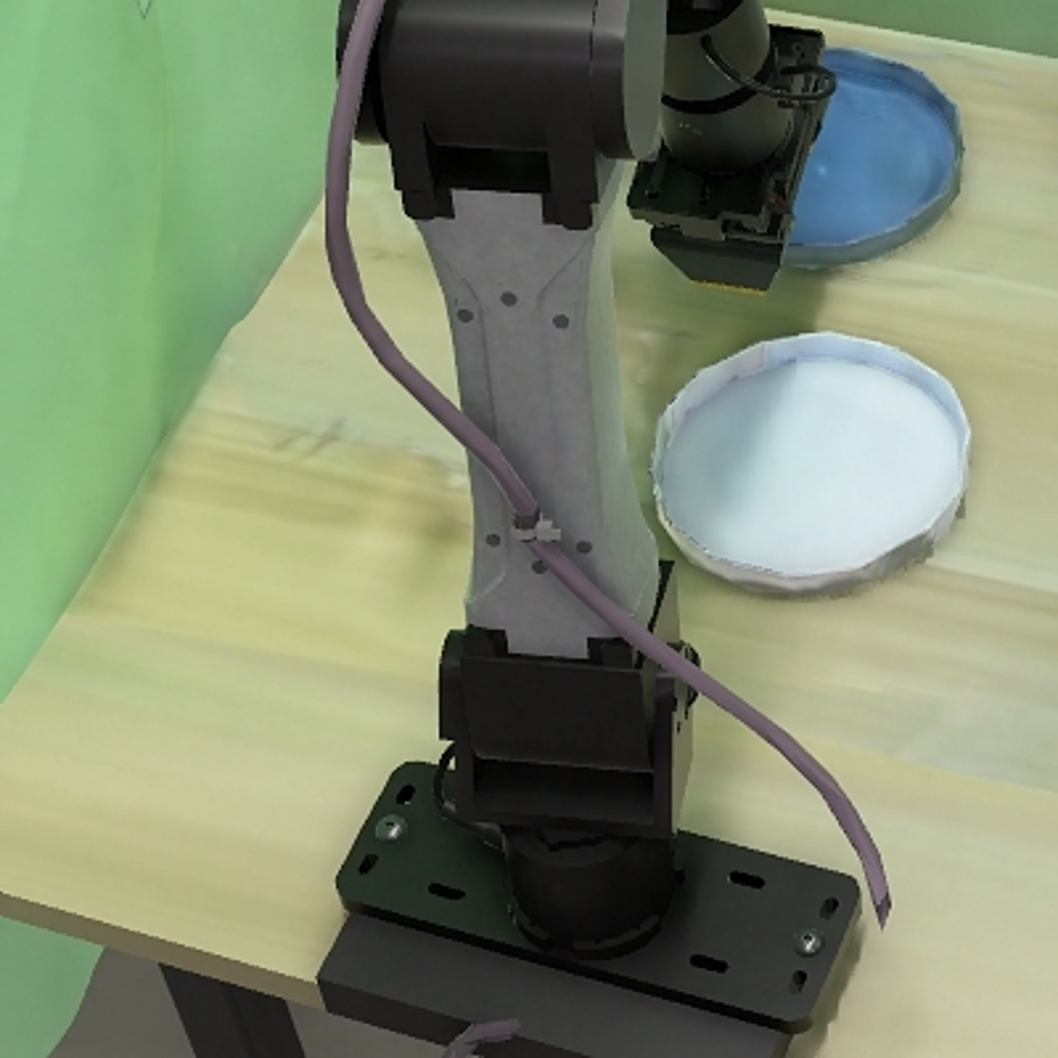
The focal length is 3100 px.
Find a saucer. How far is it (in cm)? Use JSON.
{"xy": [765, 477], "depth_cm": 137.1}
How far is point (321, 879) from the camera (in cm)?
124.5
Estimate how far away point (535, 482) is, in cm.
104.5
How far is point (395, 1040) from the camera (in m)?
2.058
